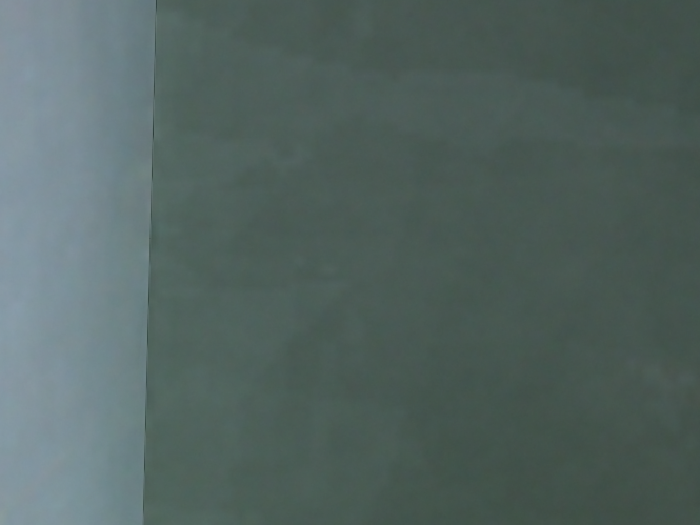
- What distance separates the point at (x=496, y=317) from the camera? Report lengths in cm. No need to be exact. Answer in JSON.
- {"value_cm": 30}
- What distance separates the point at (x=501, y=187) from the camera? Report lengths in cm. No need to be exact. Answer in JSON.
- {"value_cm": 29}
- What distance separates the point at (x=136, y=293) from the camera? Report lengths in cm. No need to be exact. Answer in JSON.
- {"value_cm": 31}
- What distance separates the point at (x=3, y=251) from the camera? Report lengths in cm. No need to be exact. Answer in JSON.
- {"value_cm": 22}
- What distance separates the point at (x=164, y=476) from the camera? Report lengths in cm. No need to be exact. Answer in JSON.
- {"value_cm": 33}
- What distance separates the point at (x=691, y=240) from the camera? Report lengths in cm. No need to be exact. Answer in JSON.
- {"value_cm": 28}
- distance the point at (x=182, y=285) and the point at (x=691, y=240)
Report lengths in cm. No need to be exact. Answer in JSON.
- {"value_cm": 17}
